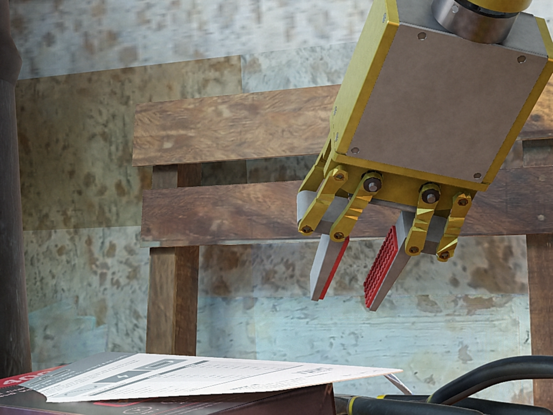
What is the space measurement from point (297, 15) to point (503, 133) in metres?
0.450

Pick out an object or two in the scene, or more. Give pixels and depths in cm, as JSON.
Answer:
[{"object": "black-handled diagonal cutters", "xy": [505, 366], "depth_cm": 62.8}]

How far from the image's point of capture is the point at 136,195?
1.031 meters

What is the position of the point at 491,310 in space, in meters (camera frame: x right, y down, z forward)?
(0.188, 0.090, 0.897)

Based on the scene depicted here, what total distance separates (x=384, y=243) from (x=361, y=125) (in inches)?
4.78

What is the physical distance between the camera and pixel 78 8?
105.4 centimetres

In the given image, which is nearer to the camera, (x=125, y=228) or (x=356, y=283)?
(x=356, y=283)

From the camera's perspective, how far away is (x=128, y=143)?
1033 millimetres

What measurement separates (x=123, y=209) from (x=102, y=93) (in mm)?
121

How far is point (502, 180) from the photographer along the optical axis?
77.5 cm

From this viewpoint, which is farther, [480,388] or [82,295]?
[82,295]

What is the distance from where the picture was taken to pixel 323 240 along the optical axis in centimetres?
63.4

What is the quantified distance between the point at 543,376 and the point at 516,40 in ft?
0.702

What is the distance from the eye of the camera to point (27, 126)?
3.541 ft

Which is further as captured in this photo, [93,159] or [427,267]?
[93,159]

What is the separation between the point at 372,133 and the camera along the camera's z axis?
0.546 metres

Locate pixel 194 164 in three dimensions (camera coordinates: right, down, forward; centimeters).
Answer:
(-7.5, -3.9, 93.5)

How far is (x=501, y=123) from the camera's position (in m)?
0.541
